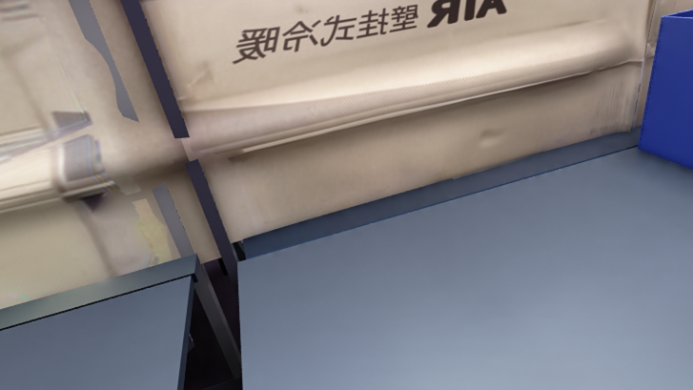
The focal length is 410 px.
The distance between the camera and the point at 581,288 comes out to 0.43 meters.
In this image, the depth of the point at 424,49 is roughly 0.57 meters.
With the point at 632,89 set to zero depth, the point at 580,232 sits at -0.18 meters.
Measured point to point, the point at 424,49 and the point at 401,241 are 0.27 meters apart.
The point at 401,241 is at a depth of 0.55 meters.
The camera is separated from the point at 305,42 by 0.53 meters.
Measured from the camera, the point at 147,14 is 0.46 meters away.
